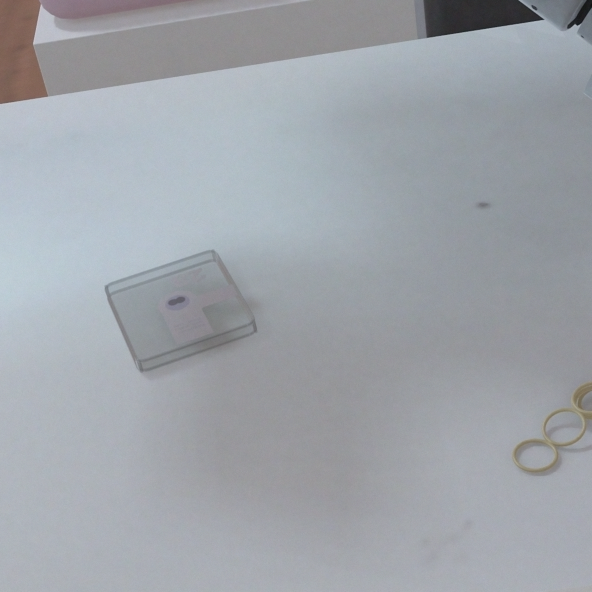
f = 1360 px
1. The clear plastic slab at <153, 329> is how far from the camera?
70.8 centimeters
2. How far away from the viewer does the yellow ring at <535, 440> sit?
61.4 centimeters
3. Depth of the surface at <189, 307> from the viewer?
71.8 centimeters
